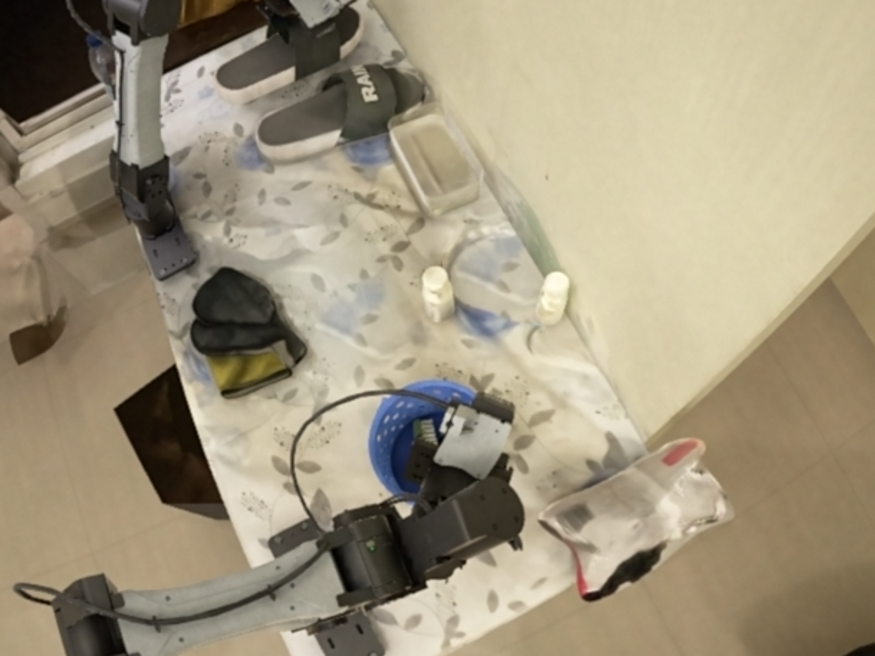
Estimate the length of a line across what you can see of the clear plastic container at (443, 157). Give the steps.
Actual size ≈ 10.3 cm
Edges: (406, 173), (468, 142)
Apparent size = sqrt((468 - 406)^2 + (173 - 142)^2) = 69 px
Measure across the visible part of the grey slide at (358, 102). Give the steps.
Actual size ≈ 28.3 cm
Edges: (256, 132), (424, 83)
Apparent size = sqrt((424 - 256)^2 + (132 - 83)^2) = 175 px
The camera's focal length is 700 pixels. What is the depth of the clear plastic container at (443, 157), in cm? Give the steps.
Distance from the camera = focal length * actual size / apparent size = 700 * 10.3 / 69 = 104.5 cm
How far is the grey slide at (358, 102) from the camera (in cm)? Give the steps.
Distance from the camera = focal length * actual size / apparent size = 700 * 28.3 / 175 = 113.2 cm
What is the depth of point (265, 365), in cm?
93.4
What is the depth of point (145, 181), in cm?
91.0
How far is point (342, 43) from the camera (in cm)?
110.9
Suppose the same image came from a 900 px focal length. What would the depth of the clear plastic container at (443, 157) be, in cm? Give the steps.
Distance from the camera = focal length * actual size / apparent size = 900 * 10.3 / 69 = 134.3 cm
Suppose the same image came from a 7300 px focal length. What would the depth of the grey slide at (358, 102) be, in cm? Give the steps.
Distance from the camera = focal length * actual size / apparent size = 7300 * 28.3 / 175 = 1180.5 cm
